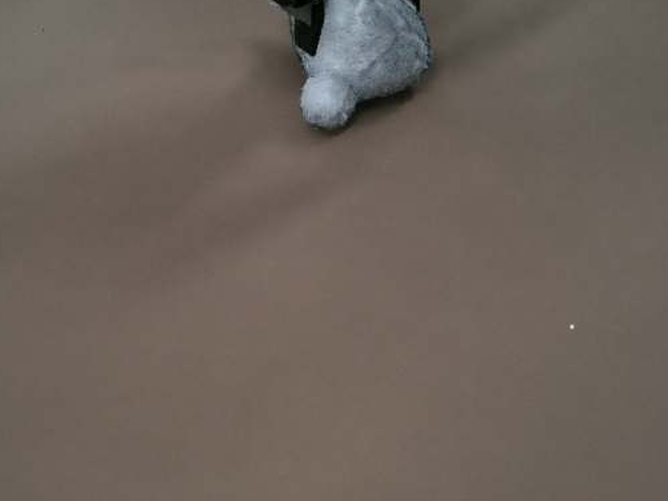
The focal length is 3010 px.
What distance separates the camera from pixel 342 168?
174.9cm

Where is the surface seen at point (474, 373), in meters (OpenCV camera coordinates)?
(0.074, 0.065, 1.594)

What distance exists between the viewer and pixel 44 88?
5.974ft

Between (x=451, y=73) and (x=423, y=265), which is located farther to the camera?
(x=451, y=73)

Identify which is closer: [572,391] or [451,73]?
[572,391]

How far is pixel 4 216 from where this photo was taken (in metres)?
1.714

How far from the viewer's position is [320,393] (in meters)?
1.582

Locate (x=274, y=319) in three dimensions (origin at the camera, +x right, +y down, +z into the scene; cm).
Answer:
(-3.3, 3.7, 163.4)

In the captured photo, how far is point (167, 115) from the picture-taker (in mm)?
1796

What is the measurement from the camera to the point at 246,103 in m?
1.805

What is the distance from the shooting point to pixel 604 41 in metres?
1.856

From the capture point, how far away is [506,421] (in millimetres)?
1562

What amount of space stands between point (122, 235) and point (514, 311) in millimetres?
229

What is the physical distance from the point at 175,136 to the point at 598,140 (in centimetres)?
24.8

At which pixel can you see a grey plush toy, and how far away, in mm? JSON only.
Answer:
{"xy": [358, 20], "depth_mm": 1760}

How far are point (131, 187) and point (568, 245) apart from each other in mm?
255

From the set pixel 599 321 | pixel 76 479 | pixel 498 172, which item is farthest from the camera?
pixel 498 172

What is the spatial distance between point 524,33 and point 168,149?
24.8 cm
